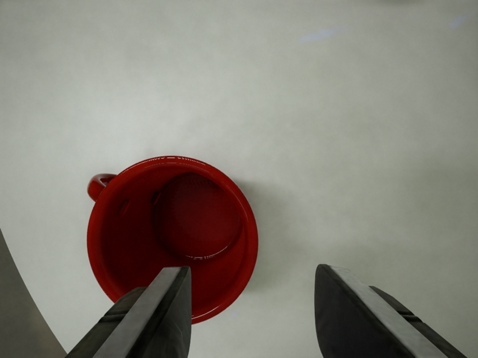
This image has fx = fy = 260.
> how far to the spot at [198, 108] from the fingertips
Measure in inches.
7.0 inches
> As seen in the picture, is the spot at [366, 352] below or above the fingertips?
Below
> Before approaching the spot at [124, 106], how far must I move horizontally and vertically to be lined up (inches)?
Left by 3.9 inches / up by 3.5 inches
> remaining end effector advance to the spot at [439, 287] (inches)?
5.7 inches
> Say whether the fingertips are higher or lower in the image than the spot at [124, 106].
Lower
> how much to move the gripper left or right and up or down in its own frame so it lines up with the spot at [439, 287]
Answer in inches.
Right by 6.5 inches / down by 2.5 inches
